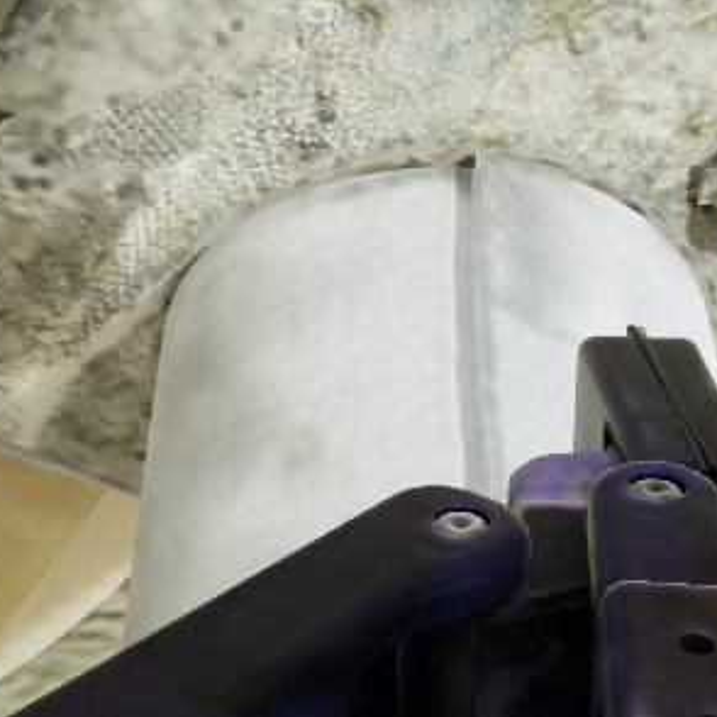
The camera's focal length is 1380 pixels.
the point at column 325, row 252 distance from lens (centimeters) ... 29.2
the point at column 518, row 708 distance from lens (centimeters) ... 12.2
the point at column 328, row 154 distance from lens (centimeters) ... 30.0
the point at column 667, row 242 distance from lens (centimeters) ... 31.6
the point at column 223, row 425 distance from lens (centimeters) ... 27.7
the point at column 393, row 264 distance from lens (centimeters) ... 28.5
